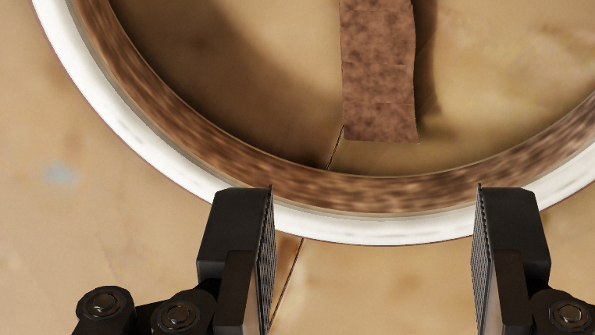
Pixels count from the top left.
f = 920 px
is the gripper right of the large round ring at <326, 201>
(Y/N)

Y.

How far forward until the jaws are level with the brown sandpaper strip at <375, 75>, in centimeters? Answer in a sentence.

To be level with the brown sandpaper strip at <375, 75>, the gripper must still advance 8.6 cm.

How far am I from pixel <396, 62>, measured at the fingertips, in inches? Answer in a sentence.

From the end effector fingertips to pixel <396, 62> it is 3.5 in.

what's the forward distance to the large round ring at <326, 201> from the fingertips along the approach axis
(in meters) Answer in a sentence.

The approach-axis offset between the TCP and the large round ring at <326, 201> is 0.069 m.

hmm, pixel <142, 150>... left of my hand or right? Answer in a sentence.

To line up with pixel <142, 150>, the gripper must shift left.

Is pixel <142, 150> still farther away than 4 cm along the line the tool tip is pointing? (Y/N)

Y.

